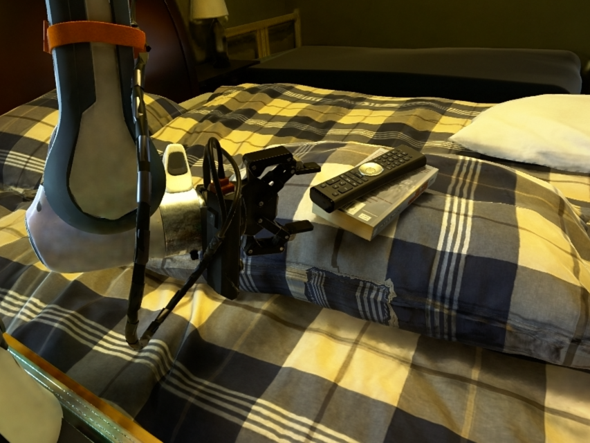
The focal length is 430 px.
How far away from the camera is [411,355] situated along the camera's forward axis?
1.930 ft

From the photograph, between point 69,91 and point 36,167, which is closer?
point 69,91

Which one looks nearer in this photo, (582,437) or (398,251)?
(582,437)

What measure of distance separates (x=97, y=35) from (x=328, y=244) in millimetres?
407

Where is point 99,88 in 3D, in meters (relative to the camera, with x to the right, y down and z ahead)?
(-0.156, -0.107, 0.344)

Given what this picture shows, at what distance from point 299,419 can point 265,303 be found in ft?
0.686

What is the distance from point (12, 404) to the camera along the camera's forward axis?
1.067ft

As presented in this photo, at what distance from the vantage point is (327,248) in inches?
25.11

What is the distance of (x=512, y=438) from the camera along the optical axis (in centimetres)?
46.9

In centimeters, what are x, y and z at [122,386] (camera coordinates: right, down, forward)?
(-23.1, 22.0, 57.4)

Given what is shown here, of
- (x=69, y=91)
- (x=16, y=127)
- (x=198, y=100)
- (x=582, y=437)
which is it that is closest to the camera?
(x=69, y=91)

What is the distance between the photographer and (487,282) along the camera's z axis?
55.0cm

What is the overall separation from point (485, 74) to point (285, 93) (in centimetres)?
106.7

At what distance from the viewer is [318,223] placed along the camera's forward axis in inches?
25.59

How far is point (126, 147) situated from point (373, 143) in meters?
0.966

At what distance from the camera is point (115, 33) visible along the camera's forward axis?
0.336 meters

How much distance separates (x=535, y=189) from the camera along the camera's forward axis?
73.4cm
